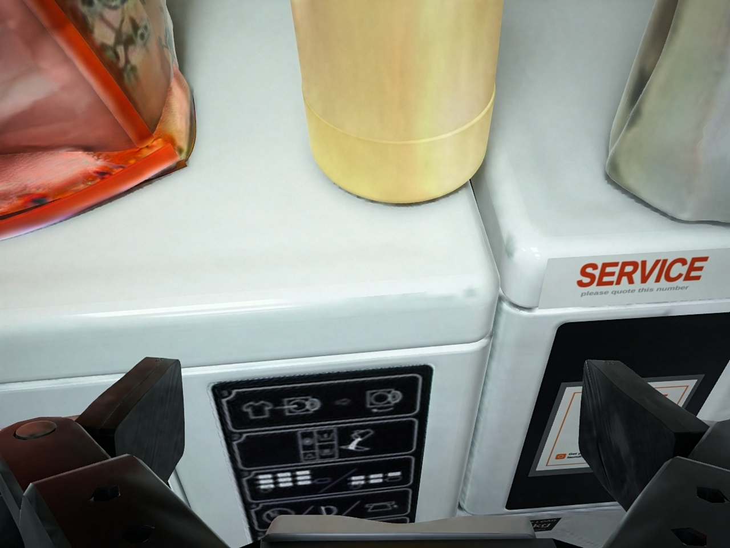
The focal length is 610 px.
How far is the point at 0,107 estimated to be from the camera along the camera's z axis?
27.0 centimetres

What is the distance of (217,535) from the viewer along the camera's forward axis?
0.055m

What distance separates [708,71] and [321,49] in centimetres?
14.5

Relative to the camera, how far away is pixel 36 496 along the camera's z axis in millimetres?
61

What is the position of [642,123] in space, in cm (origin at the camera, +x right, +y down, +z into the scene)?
(12.0, -6.5, 26.3)

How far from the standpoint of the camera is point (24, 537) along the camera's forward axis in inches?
2.59

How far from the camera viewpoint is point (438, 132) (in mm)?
263

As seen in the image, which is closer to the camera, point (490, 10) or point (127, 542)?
point (127, 542)

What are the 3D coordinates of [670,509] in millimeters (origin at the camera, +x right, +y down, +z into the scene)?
(30, 23, 58)

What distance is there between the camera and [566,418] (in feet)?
1.209

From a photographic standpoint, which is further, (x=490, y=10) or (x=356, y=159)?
(x=356, y=159)

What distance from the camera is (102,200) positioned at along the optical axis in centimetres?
29.5

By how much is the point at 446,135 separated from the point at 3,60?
0.629 ft

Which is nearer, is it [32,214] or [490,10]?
[490,10]

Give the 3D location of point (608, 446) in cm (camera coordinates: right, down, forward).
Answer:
(4.6, 3.3, 11.5)

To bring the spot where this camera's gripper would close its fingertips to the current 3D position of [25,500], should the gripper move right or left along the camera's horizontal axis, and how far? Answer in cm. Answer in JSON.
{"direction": "left", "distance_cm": 3.9}

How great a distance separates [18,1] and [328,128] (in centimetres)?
13.6

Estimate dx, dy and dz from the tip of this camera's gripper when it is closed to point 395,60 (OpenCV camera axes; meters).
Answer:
(0.007, -0.107, 0.090)

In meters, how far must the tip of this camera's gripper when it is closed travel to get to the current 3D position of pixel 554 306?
0.185

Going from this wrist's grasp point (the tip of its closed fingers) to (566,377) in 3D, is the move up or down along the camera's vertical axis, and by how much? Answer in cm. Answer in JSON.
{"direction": "down", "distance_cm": 3.3}

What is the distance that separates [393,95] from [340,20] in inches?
1.42

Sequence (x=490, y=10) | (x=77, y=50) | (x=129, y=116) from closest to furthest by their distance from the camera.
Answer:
1. (x=490, y=10)
2. (x=77, y=50)
3. (x=129, y=116)

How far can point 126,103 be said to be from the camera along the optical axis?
11.39 inches

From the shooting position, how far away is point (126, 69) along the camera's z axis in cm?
29.4

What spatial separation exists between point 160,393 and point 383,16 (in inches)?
6.37

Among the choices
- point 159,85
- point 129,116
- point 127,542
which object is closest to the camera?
point 127,542

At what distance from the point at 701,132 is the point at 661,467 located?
0.702ft
